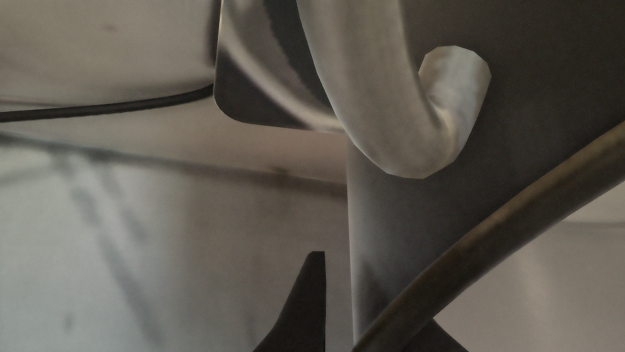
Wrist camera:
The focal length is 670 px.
farther from lens, the black power cord seen at (98, 109) or the surface at (444, 337): black power cord seen at (98, 109)
camera-to-surface at (611, 187) distance (centimeters): 6.2
lens-to-surface at (393, 263) distance (centimeters): 10.3
